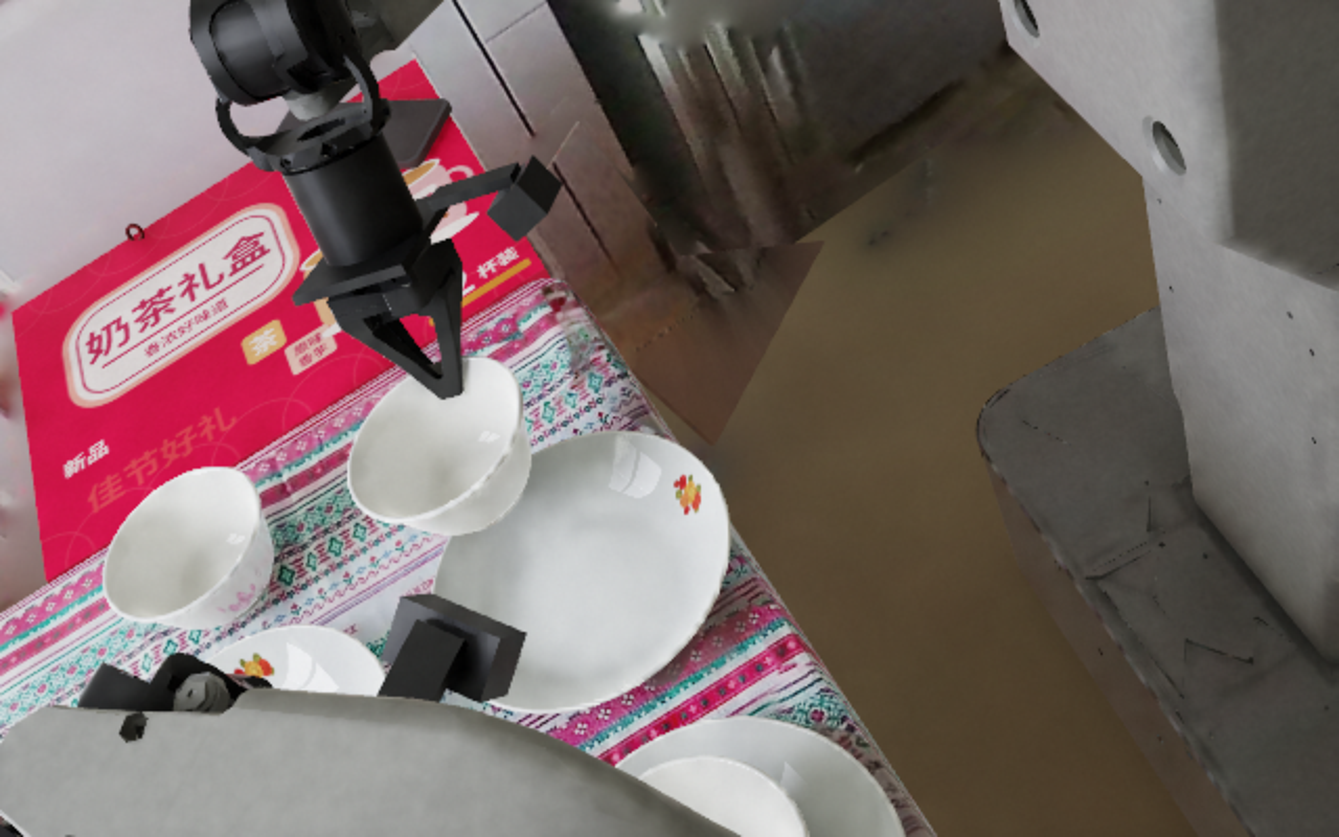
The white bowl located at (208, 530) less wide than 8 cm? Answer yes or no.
No
